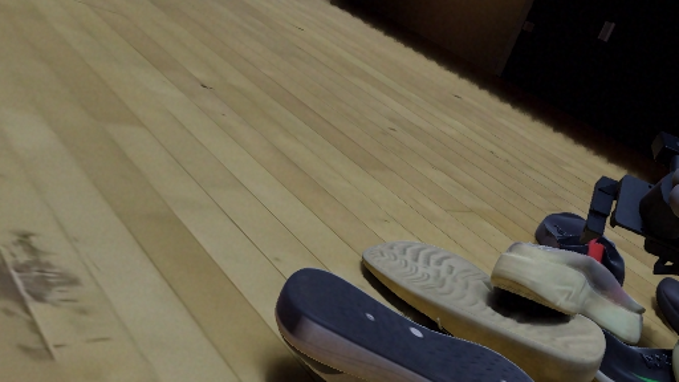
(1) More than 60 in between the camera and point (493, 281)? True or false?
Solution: False
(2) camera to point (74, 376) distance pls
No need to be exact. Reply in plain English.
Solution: I'd estimate 20 in.
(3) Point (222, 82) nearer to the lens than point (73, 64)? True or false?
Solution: False
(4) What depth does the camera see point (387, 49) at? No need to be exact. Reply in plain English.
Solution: It's about 86 in away.
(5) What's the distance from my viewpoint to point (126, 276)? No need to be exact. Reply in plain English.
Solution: 26 in from the camera.
